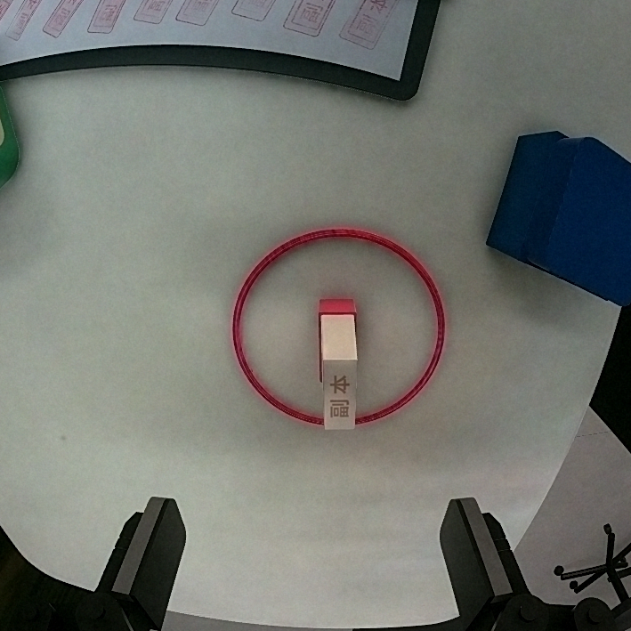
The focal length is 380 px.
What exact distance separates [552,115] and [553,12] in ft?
0.22

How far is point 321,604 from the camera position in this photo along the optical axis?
1.011 feet

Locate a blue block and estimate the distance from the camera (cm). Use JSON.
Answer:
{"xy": [546, 195], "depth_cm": 13.2}

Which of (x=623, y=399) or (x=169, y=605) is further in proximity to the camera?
(x=169, y=605)

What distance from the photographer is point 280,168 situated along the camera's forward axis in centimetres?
17.4

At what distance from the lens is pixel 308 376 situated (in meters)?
0.21

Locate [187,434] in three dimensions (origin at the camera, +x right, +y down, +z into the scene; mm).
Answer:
(-85, 77, 231)

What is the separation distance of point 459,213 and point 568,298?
0.286 feet

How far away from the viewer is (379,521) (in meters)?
0.26

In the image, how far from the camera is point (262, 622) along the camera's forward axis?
0.33m

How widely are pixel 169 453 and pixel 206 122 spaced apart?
0.21 metres

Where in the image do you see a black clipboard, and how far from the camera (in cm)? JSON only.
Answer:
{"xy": [409, 85], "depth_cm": 15.3}

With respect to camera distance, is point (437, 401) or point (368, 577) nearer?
point (437, 401)

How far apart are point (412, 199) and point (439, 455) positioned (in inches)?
6.42

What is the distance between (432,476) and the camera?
23.8 cm

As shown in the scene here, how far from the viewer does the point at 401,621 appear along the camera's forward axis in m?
0.32

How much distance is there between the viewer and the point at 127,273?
194mm

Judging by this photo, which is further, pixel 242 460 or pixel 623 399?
pixel 623 399

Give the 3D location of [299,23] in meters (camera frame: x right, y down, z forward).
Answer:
(-0.007, -0.139, 0.143)
